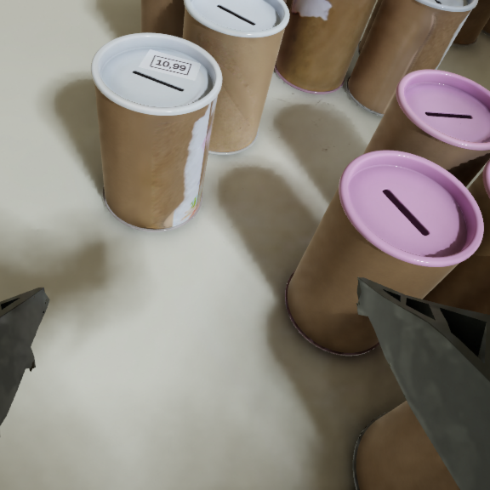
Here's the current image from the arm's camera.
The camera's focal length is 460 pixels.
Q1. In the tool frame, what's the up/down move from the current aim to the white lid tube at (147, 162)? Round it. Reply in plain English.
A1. That's 1 cm up, gripper frame.

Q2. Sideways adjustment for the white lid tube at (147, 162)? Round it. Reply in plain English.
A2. 3 cm to the left, more or less.

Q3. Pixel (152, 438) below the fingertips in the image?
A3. Yep.

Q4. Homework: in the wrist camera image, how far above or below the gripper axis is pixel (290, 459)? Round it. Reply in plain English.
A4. Around 14 cm down, I think.

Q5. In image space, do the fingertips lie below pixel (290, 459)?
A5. Nope.

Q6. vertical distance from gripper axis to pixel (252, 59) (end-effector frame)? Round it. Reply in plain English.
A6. Looks like 7 cm up.

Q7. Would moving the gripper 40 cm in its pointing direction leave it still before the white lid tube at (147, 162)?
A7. Nope

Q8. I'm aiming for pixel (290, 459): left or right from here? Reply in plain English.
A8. That's right.

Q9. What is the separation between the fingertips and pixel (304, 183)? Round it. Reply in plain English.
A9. That's about 26 cm.

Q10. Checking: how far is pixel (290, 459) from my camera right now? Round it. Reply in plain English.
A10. I'd estimate 25 cm.

